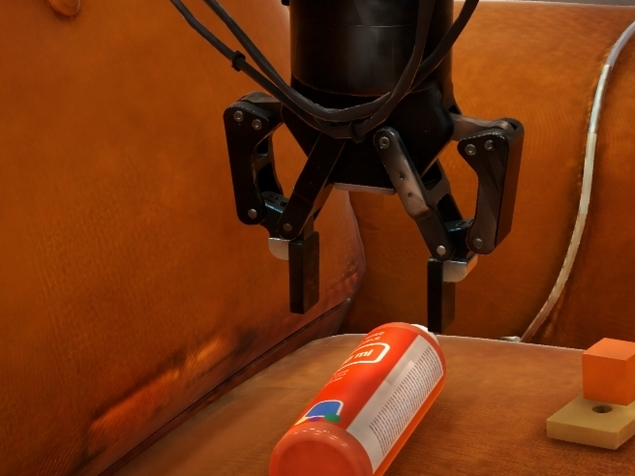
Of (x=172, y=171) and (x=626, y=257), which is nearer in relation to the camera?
(x=172, y=171)

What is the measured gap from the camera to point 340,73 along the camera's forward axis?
944mm

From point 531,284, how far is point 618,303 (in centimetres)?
5.2

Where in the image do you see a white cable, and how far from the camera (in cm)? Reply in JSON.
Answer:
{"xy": [549, 301], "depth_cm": 121.1}

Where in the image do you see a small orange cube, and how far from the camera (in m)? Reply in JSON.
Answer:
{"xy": [620, 372], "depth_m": 1.076}

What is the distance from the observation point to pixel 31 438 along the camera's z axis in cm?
98.4

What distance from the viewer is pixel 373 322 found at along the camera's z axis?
4.256ft

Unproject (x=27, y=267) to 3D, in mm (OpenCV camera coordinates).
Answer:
(-136, 14, 995)

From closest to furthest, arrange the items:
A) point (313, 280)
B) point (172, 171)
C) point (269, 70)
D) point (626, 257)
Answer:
point (269, 70) < point (313, 280) < point (172, 171) < point (626, 257)

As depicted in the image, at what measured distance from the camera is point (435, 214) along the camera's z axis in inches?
38.47

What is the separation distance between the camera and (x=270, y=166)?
102.6 cm

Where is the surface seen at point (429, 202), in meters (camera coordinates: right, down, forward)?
(0.051, -0.016, 0.974)

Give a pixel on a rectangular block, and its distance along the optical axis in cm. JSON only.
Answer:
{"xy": [569, 427], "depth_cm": 106.4}

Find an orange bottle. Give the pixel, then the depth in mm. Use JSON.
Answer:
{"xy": [386, 408], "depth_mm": 1028}

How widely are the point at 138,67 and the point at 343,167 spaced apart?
0.165m

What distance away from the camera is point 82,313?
1.023 metres

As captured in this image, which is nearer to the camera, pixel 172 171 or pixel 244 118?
pixel 244 118

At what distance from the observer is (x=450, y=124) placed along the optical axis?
3.164ft

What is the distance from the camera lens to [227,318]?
44.84 inches

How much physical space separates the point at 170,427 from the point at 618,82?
333 mm

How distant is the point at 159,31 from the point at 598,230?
0.282 meters
